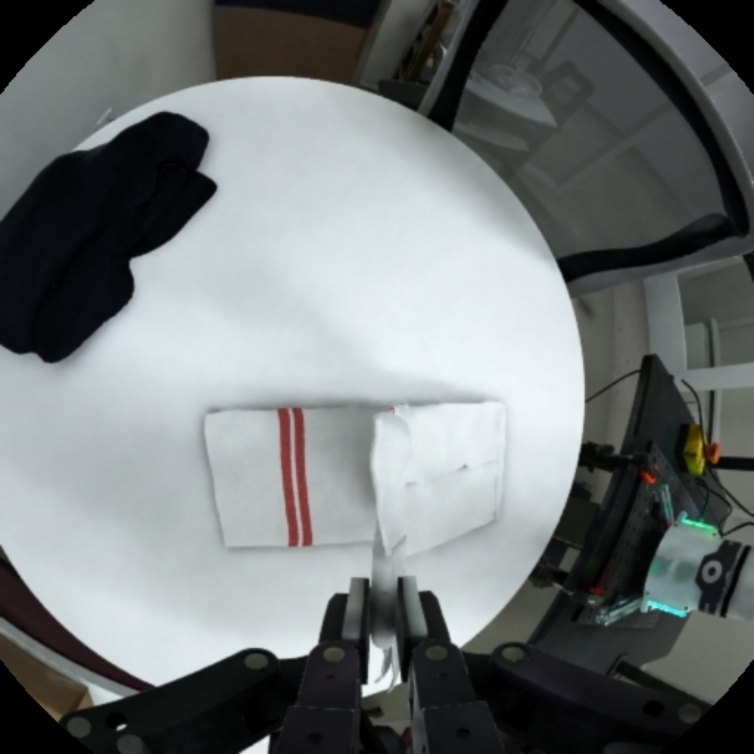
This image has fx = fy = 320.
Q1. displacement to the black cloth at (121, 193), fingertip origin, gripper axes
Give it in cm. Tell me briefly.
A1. 27.8 centimeters left, 28.7 centimeters up and 11.4 centimeters forward.

